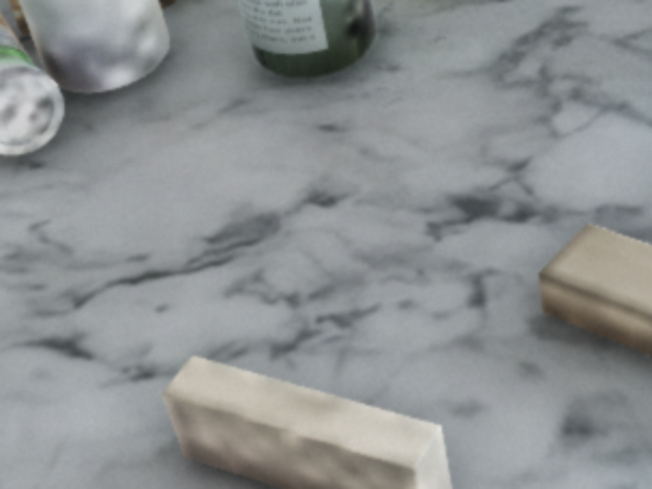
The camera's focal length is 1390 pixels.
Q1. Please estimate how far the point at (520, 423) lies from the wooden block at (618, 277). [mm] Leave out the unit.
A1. 49

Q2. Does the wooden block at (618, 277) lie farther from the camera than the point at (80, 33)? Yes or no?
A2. No

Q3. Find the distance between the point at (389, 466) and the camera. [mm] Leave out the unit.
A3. 331

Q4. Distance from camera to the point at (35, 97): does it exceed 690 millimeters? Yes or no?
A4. No

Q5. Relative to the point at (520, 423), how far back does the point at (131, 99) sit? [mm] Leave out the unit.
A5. 158

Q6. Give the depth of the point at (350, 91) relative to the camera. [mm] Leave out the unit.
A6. 503

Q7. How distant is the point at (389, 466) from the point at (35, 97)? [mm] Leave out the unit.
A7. 232

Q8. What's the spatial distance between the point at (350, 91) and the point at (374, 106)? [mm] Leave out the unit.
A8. 14

